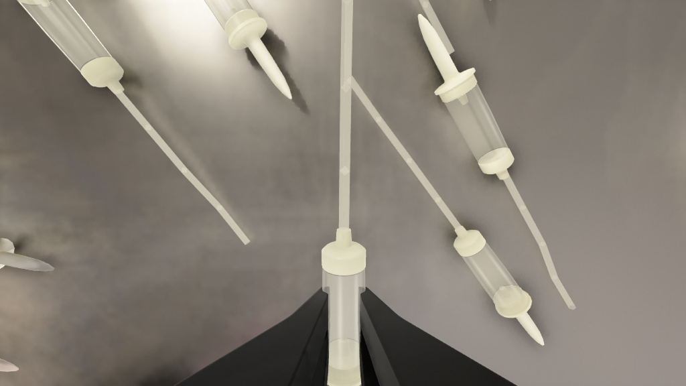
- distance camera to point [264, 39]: 13 centimeters
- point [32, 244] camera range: 15 centimeters
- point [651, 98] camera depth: 13 centimeters
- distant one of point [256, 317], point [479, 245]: point [256, 317]
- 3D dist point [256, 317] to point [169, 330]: 5 centimeters
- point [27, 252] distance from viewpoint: 15 centimeters
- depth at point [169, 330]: 16 centimeters
